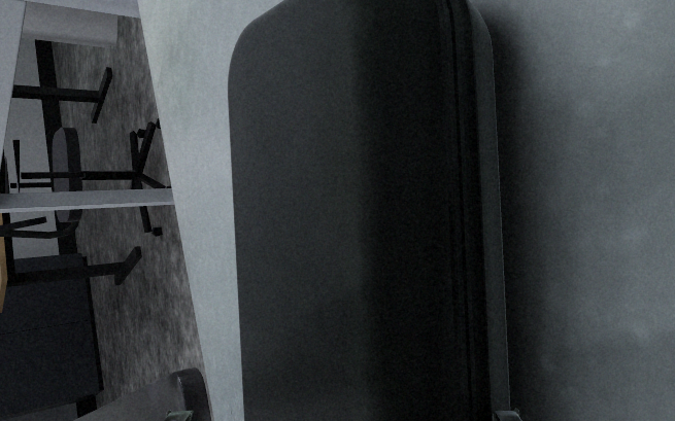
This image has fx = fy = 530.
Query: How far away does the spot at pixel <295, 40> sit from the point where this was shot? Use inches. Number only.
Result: 6.5
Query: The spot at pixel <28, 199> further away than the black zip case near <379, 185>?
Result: Yep.
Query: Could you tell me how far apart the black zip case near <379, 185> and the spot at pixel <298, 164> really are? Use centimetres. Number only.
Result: 3.6
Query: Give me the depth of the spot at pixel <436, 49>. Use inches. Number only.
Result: 5.7
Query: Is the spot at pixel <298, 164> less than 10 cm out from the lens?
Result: Nope.
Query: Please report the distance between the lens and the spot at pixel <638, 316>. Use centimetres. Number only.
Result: 13.9
